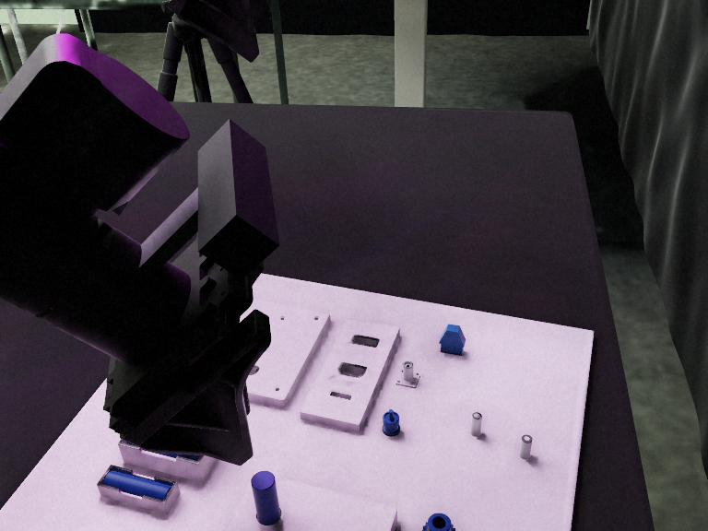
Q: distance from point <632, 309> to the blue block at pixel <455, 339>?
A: About 1353 millimeters
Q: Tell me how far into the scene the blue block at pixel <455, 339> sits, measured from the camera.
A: About 640 millimeters
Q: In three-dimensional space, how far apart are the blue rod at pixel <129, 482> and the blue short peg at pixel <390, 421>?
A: About 193 millimeters
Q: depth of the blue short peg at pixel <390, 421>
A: About 578 millimeters
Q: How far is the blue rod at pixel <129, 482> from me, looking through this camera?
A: About 542 millimeters
